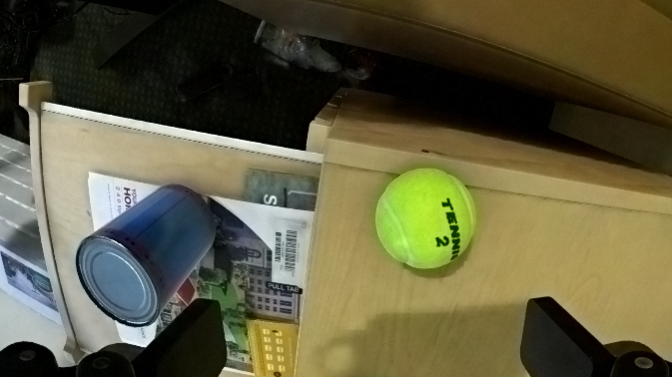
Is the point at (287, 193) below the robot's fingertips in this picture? no
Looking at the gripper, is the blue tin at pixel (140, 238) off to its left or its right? left
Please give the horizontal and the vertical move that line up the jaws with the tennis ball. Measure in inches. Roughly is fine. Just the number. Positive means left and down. (-1, -1)
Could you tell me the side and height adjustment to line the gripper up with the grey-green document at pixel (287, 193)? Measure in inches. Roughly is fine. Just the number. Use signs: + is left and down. (+3, +0)
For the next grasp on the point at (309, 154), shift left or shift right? left
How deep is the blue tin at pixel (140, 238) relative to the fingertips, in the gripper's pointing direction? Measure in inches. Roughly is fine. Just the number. 4
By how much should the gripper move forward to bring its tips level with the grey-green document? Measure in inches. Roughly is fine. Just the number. 8
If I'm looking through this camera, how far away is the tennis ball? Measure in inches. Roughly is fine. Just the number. 8
